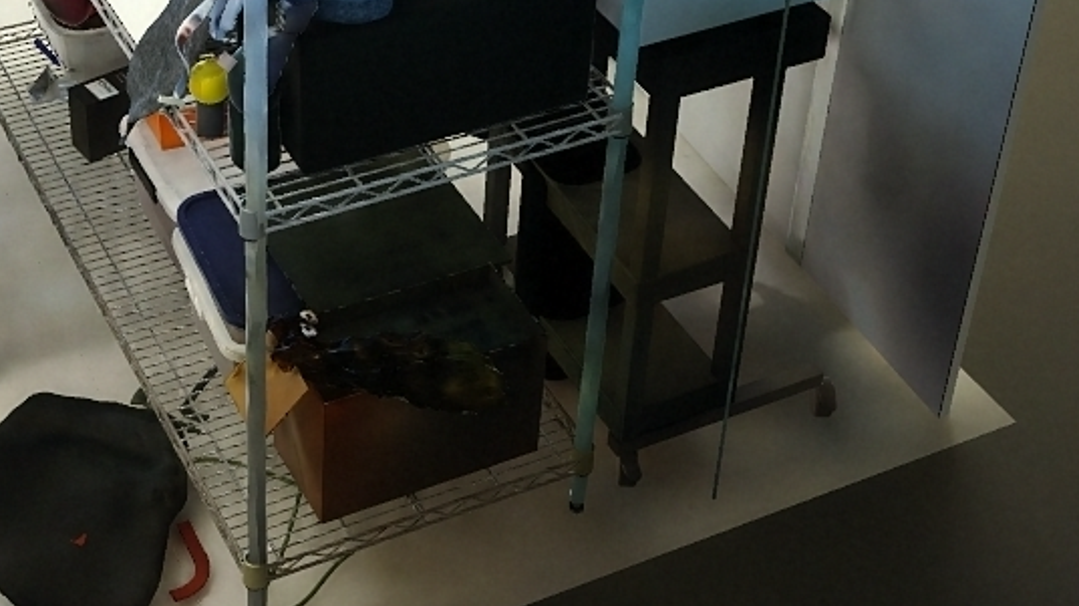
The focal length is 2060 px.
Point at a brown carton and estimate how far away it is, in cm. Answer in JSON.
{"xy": [447, 411], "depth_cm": 265.8}
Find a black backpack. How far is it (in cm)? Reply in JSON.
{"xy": [61, 518], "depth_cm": 279.5}
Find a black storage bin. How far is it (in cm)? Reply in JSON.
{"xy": [371, 105], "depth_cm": 243.4}
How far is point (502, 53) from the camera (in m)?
2.485
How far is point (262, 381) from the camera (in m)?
2.536
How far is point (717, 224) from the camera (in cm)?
289.3
